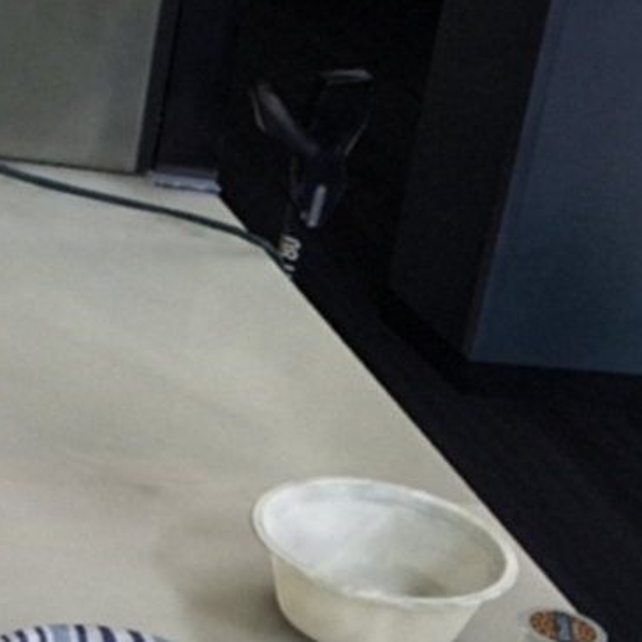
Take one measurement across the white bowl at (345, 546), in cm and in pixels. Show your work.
Real span ≈ 13.1 cm
Edge pixels: (258, 540), (490, 598)
Span in pixels = √((490 − 258)² + (598 − 540)²) = 239 px
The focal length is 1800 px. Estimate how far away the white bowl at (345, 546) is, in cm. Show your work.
Distance from the camera = focal length × real span ÷ span in pixels = 1800 × 13.1 ÷ 239 = 98.7 cm
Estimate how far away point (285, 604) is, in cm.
101.7
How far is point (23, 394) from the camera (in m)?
1.234
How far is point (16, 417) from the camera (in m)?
1.197
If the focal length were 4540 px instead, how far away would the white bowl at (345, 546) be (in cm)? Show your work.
Distance from the camera = focal length × real span ÷ span in pixels = 4540 × 13.1 ÷ 239 = 248.8 cm
